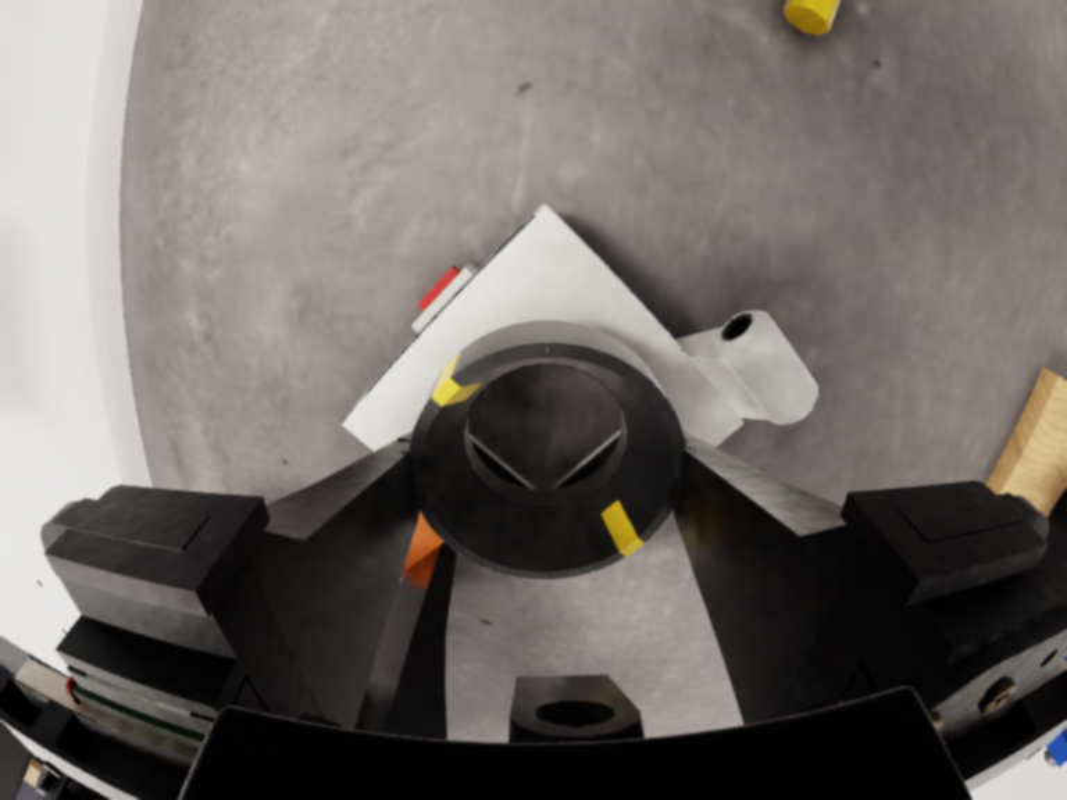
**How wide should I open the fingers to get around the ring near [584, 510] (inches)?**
2

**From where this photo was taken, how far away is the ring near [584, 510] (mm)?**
131

